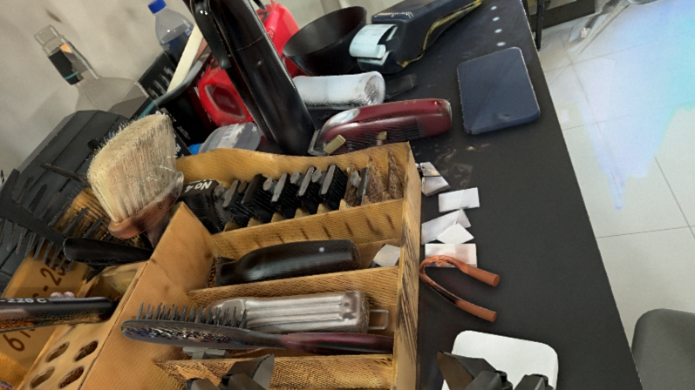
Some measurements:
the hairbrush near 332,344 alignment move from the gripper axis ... Left 1 cm, down 2 cm.
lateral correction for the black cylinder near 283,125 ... Left 8 cm.
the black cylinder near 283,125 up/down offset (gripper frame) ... Up 21 cm.
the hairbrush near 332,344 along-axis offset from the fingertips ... 10 cm.
